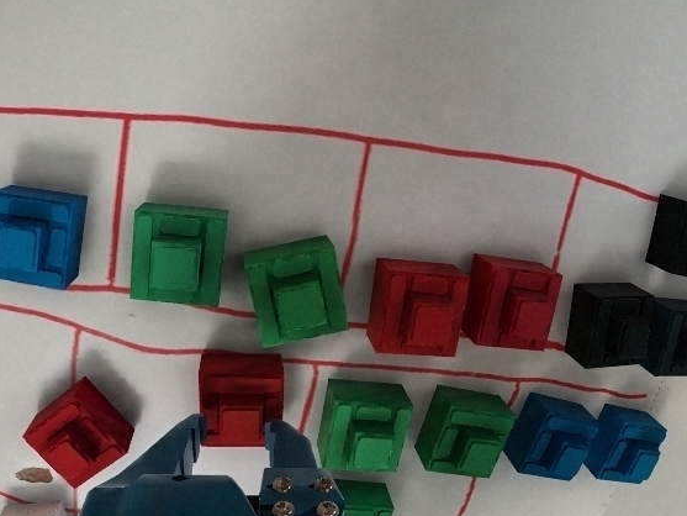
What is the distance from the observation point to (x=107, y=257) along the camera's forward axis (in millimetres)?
207

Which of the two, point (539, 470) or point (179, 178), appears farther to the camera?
point (539, 470)

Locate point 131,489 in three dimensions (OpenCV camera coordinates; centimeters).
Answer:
(-5.2, 5.7, 12.7)

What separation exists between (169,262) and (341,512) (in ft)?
0.33

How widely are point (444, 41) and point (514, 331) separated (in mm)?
111

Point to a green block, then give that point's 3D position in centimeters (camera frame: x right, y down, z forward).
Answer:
(168,257), at (-5.6, -0.1, 18.0)

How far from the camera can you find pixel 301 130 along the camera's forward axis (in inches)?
8.21

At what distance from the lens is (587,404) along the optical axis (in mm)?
260

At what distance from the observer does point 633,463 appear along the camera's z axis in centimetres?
23.8

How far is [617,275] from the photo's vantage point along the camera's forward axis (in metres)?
0.24

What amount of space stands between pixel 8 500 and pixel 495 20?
0.30m

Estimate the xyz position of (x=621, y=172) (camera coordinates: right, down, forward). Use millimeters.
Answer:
(122, -40, 234)

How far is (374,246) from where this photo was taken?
0.734ft

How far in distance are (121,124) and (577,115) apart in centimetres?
17.9

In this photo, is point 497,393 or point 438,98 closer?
point 438,98

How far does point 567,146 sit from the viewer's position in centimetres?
22.7

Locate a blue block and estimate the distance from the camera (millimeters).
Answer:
(547, 438), 234 millimeters

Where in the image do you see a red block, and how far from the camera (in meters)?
(532, 290), 0.217 meters

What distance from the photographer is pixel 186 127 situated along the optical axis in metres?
0.20

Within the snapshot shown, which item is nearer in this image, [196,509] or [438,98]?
[196,509]
